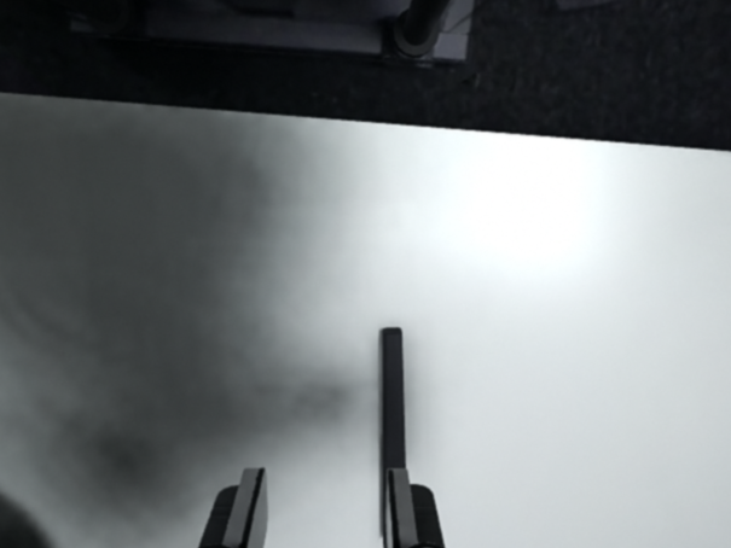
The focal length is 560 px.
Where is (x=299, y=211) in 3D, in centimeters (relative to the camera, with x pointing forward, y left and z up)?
(24.9, 3.0, 2.7)

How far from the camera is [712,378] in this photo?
0.874ft

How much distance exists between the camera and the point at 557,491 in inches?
11.02

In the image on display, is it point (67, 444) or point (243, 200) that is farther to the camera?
point (67, 444)

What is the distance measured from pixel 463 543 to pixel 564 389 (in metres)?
0.10

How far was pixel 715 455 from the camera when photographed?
275 mm

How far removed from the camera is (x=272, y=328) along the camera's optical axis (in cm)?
26.1

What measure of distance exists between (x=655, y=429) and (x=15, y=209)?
0.32 meters

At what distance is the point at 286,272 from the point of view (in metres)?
0.26

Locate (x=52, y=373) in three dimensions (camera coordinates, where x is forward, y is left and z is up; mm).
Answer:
(267, 151, -48)

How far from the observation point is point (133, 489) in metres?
0.28

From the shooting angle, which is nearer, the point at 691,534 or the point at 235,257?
the point at 235,257

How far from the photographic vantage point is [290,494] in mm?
281

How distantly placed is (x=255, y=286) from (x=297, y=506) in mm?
116

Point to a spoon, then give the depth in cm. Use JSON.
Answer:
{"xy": [396, 423], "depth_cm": 26.0}

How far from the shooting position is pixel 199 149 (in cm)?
24.3

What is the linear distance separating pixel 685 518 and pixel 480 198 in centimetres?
19.3
